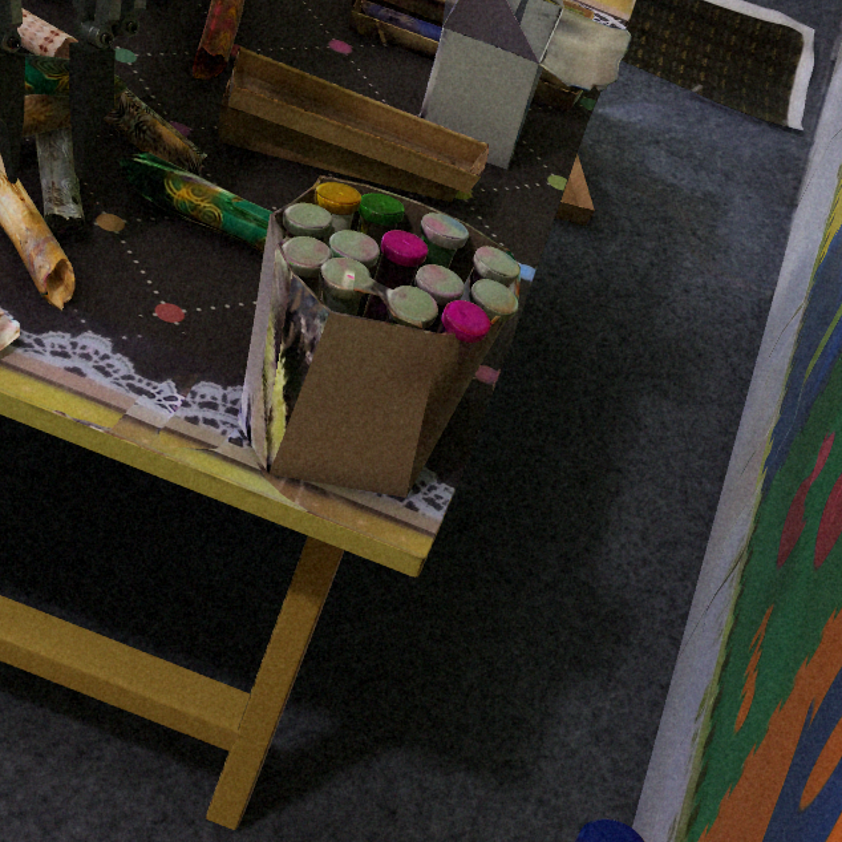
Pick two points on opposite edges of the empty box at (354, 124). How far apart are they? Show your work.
True span ≈ 3.0 cm
Endpoints: (345, 148), (366, 97)
Apparent span = sqrt((366 - 345)^2 + (148 - 97)^2) = 55 px
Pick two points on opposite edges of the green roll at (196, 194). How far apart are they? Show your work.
True span ≈ 2.3 cm
Endpoints: (183, 221), (204, 179)
Apparent span = sqrt((204 - 183)^2 + (221 - 179)^2) = 47 px
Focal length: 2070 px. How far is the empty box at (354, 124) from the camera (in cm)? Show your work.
Depth = focal length * true span / apparent span = 2070 * 3.0 / 55 = 112.9 cm
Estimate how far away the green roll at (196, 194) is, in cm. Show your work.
Depth = focal length * true span / apparent span = 2070 * 2.3 / 47 = 101.3 cm
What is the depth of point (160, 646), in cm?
115.6
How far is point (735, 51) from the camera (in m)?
1.91
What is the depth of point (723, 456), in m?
1.45
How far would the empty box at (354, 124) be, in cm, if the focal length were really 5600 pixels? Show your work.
Depth = focal length * true span / apparent span = 5600 * 3.0 / 55 = 305.5 cm
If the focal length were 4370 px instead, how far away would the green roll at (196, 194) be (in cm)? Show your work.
Depth = focal length * true span / apparent span = 4370 * 2.3 / 47 = 213.9 cm
